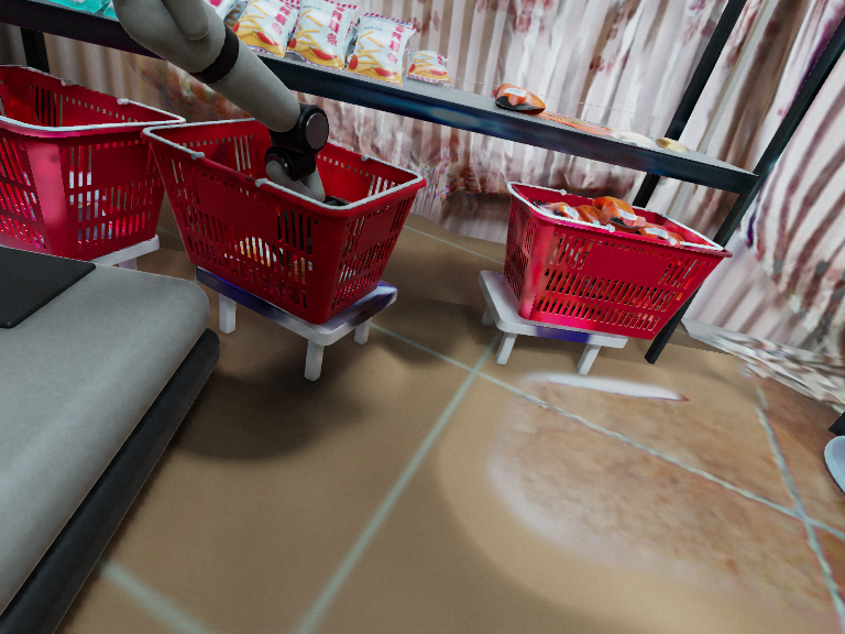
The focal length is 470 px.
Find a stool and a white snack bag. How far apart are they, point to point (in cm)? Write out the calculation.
Stool: at (377, 301), depth ≈ 82.8 cm
White snack bag: at (320, 18), depth ≈ 80.9 cm
Gap in the image plane ≈ 50.1 cm
Depth gap = 82.8 - 80.9 = 1.9 cm
Straight-line distance = √(gap in the image plane² + depth gap²) = √(50.1² + 1.9²) = 50.1 cm
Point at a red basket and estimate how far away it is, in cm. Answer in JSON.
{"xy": [215, 207], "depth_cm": 68.3}
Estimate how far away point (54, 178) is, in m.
0.609
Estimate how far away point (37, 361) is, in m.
0.443
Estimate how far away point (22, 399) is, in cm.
40.3
